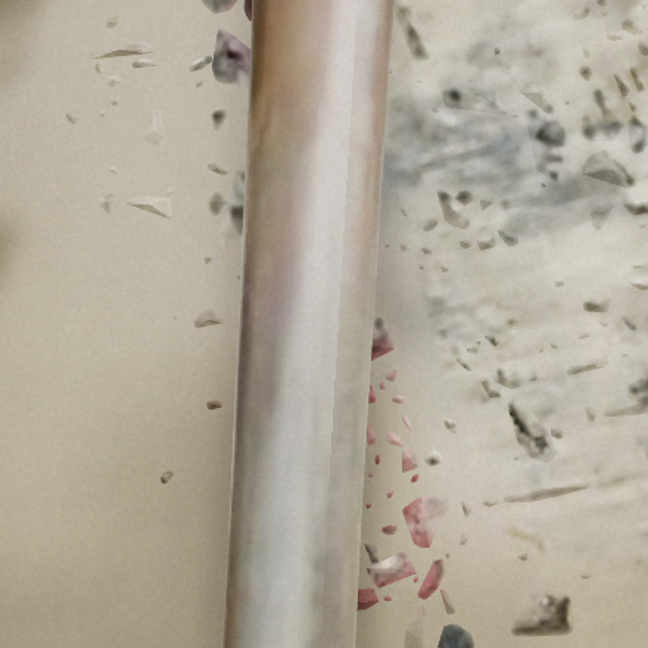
The difference in camera distance, the spot at pixel (150, 183) minus the spot at pixel (547, 448), is 0.020 m.
The camera sees the spot at pixel (407, 77) at a depth of 0.122 m.
The z-distance from the camera to the spot at pixel (196, 187) is 0.126 m.
The actual distance between the spot at pixel (542, 64) and the spot at pixel (150, 218) is close to 0.102 m.
Taking depth into account, the spot at pixel (150, 183) and the spot at pixel (547, 448) are 0.115 m apart.
In the real scene, the spot at pixel (196, 187) and the spot at pixel (505, 83) are separated by 0.079 m, point to point.
The z-distance from the camera to the spot at pixel (542, 64) is 0.118 m.
The spot at pixel (150, 218) sits 0.127 m from the camera.
